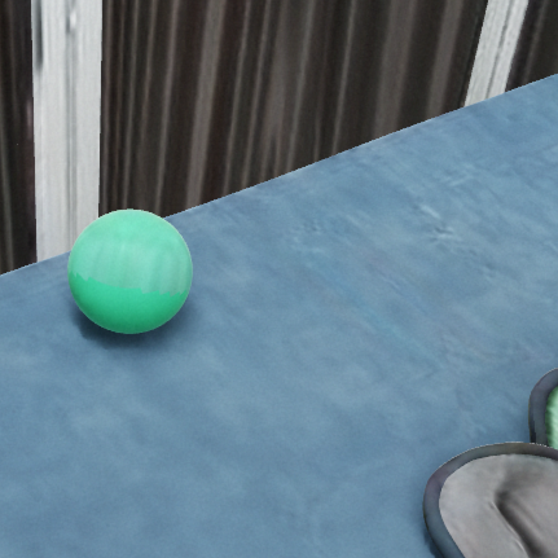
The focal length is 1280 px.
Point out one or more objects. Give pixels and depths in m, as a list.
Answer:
- green ball (150, 262): 0.626 m

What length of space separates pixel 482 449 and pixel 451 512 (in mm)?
39

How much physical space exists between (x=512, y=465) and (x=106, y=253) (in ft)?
0.715

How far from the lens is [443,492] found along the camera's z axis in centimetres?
58.7

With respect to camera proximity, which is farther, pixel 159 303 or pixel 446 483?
pixel 159 303

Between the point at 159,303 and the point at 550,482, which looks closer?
the point at 550,482

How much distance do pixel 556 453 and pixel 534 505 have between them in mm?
33

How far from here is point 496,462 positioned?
59.6cm

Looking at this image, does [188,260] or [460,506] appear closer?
[460,506]

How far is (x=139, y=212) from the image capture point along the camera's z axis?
2.111 ft

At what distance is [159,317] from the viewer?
640 mm

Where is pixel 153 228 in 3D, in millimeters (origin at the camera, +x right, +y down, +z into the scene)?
(-62, -25, 635)

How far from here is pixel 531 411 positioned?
627 millimetres

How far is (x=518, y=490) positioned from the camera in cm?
58.4

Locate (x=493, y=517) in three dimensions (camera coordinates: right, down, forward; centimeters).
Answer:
(9.6, 10.6, 57.2)

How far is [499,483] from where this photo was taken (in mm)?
590

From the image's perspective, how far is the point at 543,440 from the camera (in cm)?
61.3

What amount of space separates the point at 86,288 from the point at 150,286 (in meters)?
0.032
